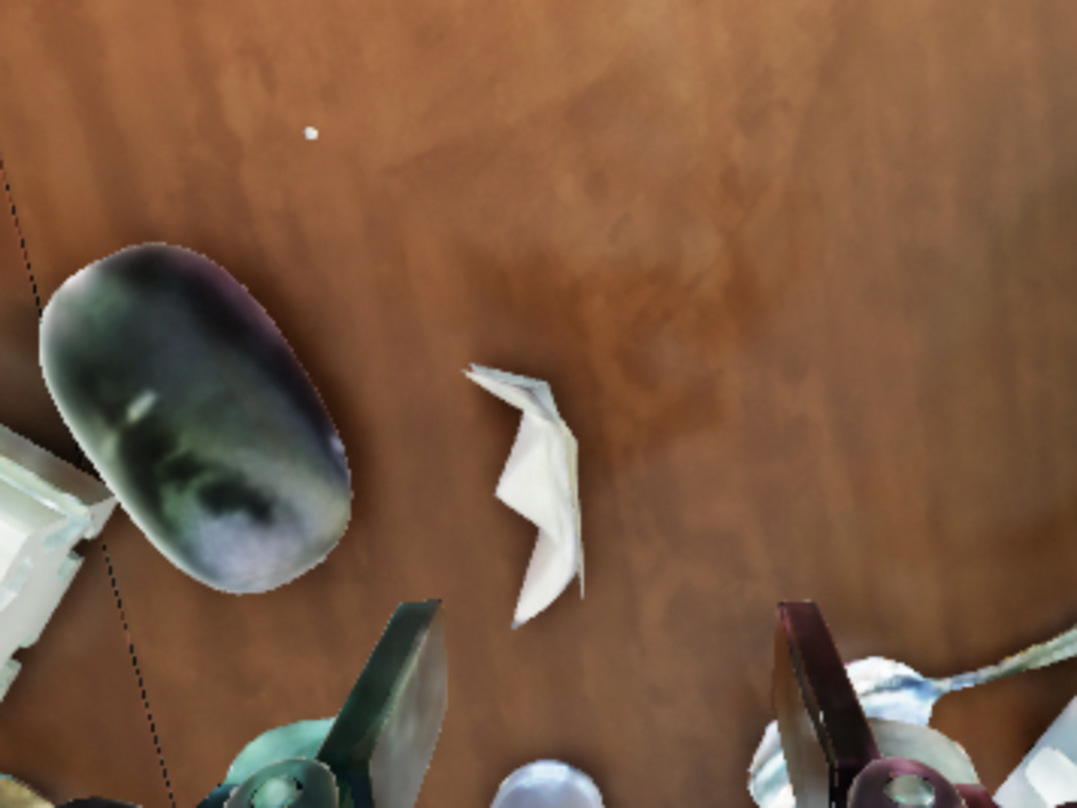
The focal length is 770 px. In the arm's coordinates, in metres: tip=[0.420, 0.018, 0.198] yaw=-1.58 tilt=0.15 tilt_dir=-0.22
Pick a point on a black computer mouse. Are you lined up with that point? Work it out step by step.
Black computer mouse: pixel (237, 491)
Going straight down, the gripper lands at: (610, 477)
Error right in the picture ~ -0.097 m
Error up in the picture ~ 0.006 m
Picture right, in the arm's axes = (cos(yaw), sin(yaw)) = (cos(-1.58), sin(-1.58)) = (-0.009, -1.000)
Picture up, in the arm's axes = (-sin(yaw), cos(yaw)) = (1.000, -0.009)
Move = error right * picture right + error up * picture up = -0.097 * (-0.009, -1.000) + 0.006 * (1.000, -0.009) = (0.007, 0.097) m
Goal = tip + move = (0.420, 0.018) + (0.007, 0.097) = (0.427, 0.115) m
Distance to move = sqrt(0.007**2 + 0.097**2) = 0.097 m
Lined up (within 0.02 m)? 0.097 >= 0.02, so no
